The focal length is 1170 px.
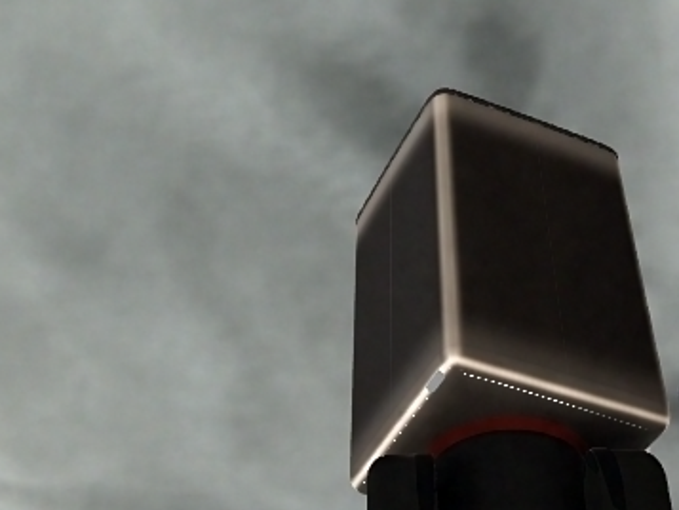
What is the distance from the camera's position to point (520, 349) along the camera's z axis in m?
0.12

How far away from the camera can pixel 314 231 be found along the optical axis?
24.1 cm

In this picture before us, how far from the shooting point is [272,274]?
0.25 meters

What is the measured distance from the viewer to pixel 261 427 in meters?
0.28

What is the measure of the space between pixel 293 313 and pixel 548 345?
0.14 metres

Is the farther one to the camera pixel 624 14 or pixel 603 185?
pixel 624 14

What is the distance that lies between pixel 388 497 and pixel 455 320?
1.9cm

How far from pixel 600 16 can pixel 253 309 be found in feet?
0.33

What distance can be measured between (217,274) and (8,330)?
0.166ft

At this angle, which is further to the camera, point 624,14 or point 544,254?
point 624,14

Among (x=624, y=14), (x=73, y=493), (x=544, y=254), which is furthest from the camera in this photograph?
(x=73, y=493)

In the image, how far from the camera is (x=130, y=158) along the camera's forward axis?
22.8cm

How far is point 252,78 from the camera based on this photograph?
0.692 ft

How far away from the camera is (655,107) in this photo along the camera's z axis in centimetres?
21.5

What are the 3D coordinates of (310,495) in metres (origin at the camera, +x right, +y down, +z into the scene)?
(-0.007, 0.062, 0.304)

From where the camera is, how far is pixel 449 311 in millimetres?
117

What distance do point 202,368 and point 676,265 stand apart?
0.11 m

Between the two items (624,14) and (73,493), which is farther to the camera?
(73,493)

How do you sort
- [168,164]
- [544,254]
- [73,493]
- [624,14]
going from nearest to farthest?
[544,254] < [624,14] < [168,164] < [73,493]

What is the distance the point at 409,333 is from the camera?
124 millimetres

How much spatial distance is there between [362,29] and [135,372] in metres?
0.11

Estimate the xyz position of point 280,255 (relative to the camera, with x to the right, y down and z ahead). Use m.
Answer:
(-0.012, 0.000, 0.246)

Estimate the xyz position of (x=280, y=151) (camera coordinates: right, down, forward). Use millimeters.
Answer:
(-11, -20, 226)
